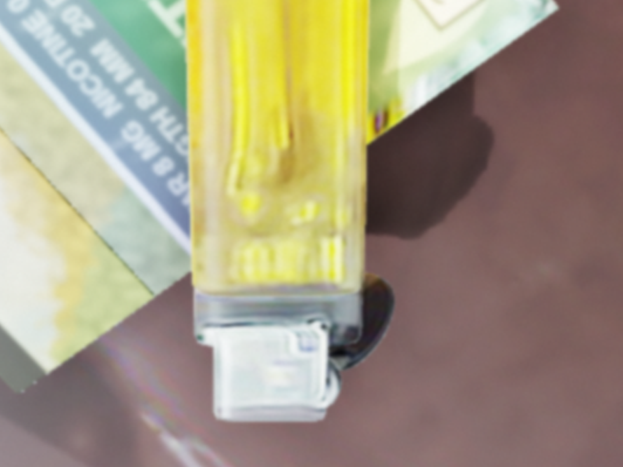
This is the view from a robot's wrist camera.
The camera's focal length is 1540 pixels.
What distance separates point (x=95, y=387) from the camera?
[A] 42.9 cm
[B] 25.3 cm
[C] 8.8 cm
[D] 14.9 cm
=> B
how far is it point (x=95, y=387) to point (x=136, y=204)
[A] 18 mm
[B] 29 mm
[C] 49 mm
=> C
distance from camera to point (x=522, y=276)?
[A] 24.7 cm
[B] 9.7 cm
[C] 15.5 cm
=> A
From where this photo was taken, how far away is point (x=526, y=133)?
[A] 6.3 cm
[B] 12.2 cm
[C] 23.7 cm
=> C
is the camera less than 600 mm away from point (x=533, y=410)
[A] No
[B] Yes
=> B
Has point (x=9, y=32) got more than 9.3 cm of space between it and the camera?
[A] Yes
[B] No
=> A
